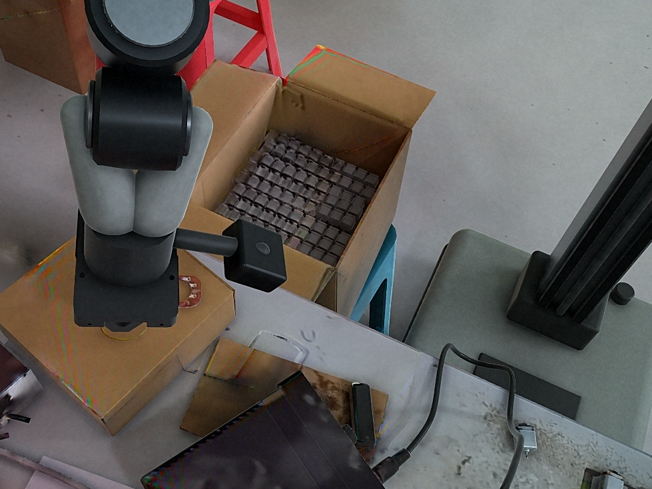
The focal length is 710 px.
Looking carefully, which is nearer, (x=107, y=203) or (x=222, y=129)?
(x=107, y=203)

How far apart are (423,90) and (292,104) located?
0.665ft

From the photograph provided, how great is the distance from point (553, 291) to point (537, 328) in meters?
0.13

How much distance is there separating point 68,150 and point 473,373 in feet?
3.38

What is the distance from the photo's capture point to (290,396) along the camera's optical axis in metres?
0.54

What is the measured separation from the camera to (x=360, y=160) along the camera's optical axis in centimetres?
111.2

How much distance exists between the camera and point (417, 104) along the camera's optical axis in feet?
3.52

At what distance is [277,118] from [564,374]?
718 mm

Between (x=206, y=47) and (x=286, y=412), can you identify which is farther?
(x=206, y=47)

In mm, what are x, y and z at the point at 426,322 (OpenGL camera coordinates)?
(195, -150, -1366)

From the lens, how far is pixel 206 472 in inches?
20.21

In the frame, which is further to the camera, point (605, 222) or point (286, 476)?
point (605, 222)

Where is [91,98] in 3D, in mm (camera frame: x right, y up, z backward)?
(-130, 81, -392)

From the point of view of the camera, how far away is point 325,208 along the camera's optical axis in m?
1.05

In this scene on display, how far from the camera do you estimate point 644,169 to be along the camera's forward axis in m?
0.97

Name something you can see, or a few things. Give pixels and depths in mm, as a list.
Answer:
- small closed carton [160, 352]: 593 mm
- black block [363, 418]: 614 mm
- black cable [513, 463]: 482 mm
- red ring [195, 297]: 622 mm
- blue stool [378, 297]: 1394 mm

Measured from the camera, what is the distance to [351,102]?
1057mm

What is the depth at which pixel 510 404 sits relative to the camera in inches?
25.33
